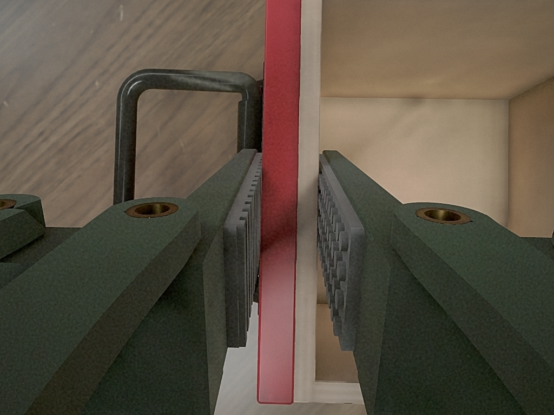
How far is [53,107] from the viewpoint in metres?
0.212

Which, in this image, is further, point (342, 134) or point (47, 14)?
point (47, 14)

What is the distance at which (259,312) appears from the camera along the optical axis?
97 millimetres

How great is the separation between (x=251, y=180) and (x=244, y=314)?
32 millimetres

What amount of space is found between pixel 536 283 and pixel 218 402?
0.695 feet

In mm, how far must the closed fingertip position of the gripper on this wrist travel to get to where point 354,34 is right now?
55

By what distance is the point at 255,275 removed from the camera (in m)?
0.082

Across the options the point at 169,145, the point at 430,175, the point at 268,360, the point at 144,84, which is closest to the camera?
the point at 268,360

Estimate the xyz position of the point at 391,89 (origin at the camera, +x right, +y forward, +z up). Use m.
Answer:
(0.053, 0.173, 0.055)

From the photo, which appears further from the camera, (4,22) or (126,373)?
(4,22)

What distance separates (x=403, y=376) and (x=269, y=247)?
5.6 centimetres

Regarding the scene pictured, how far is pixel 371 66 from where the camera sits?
0.148 meters

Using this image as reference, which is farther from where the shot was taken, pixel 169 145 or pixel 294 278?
pixel 169 145

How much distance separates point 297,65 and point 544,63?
0.349ft

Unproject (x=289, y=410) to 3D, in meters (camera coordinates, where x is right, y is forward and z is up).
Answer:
(0.007, 0.206, -0.112)

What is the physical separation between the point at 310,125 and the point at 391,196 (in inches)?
1.49

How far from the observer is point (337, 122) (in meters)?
0.186

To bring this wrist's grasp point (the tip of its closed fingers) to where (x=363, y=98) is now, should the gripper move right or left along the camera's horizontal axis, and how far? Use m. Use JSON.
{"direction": "right", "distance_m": 0.039}

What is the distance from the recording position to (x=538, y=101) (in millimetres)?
162

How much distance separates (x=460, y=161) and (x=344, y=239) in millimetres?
152

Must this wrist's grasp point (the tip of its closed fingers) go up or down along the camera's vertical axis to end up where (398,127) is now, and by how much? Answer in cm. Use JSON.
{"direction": "up", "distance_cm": 3.3}

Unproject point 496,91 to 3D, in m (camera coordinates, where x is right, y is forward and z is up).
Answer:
(0.101, 0.173, 0.054)

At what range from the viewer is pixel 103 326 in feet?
0.079

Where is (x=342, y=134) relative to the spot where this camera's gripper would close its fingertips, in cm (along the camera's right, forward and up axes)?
(2.9, 6.6, 3.0)

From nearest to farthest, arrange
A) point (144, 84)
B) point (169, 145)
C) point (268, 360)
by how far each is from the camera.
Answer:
point (268, 360) < point (144, 84) < point (169, 145)

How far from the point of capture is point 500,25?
0.377 ft

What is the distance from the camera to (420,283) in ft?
0.133
